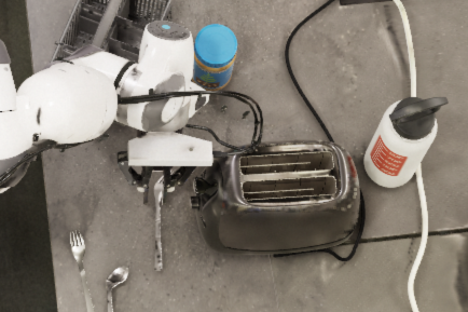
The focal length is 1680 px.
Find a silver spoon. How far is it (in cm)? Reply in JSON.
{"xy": [120, 272], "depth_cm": 281.7}
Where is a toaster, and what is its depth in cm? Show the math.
Location: (317, 214)
Edges: (188, 203), (360, 191)
Span in the image = √((360 - 188)² + (203 - 191)²) = 172 px
Real span ≈ 28.8 cm
Depth = focal length · real span / span in the image = 1680 · 28.8 / 172 = 281.3 cm
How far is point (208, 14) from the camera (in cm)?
298.8
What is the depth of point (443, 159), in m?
2.93
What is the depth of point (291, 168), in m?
2.81
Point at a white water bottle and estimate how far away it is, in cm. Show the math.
Location: (402, 158)
Edges: (374, 134), (421, 160)
Span in the image = √((421 - 374)² + (160 - 134)²) = 54 px
Real span ≈ 8.9 cm
Depth = focal length · real span / span in the image = 1680 · 8.9 / 54 = 276.9 cm
